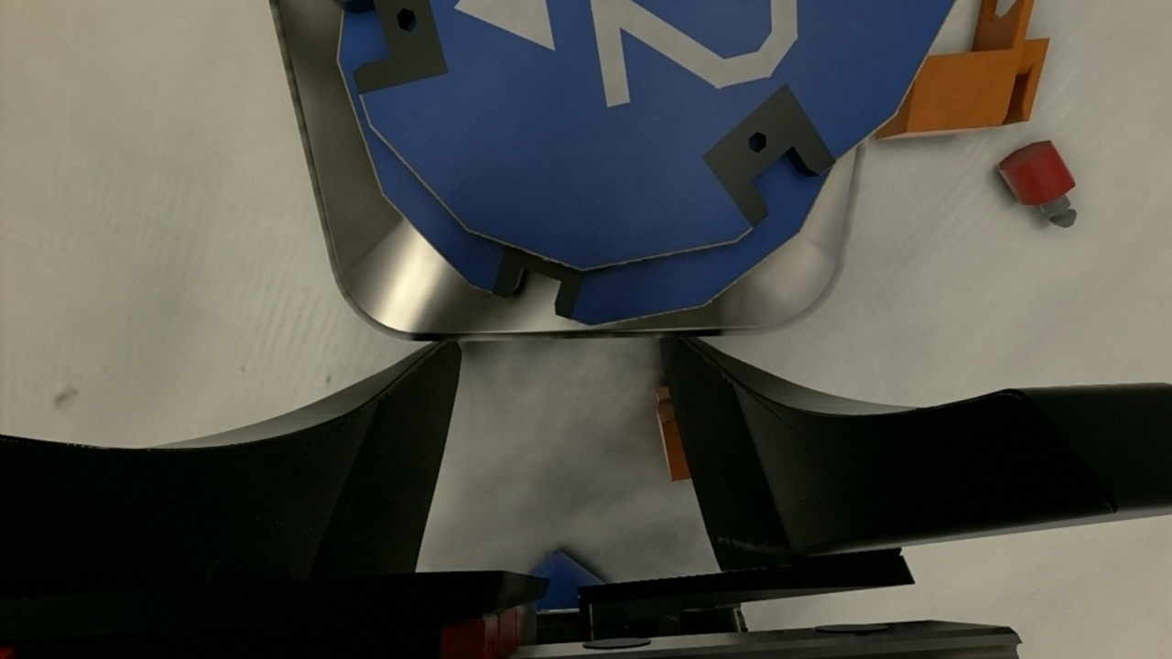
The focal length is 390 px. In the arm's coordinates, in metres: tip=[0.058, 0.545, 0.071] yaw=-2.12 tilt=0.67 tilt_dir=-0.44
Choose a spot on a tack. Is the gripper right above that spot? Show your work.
Tack: pixel (1049, 187)
Spot straight below the gripper: (561, 319)
Gap right in the image ≈ 0.159 m
Gap up in the image ≈ 0.045 m
Image right, in the arm's axes = (cos(yaw), sin(yaw)) = (cos(-2.12), sin(-2.12)) = (-0.522, -0.853)
Image up, in the arm's axes = (-sin(yaw), cos(yaw)) = (0.853, -0.522)
Move = gap right × image right + gap up × image up = 0.159 × (-0.522, -0.853) + 0.045 × (0.853, -0.522) = (-0.045, -0.159) m
Goal = tip + move = (0.058, 0.545) + (-0.045, -0.159) = (0.013, 0.386) m
Length of the move = √((-0.045)² + (-0.159)²) = 0.165 m
Lined up (within 0.02 m)? 0.165 ≥ 0.02, so no
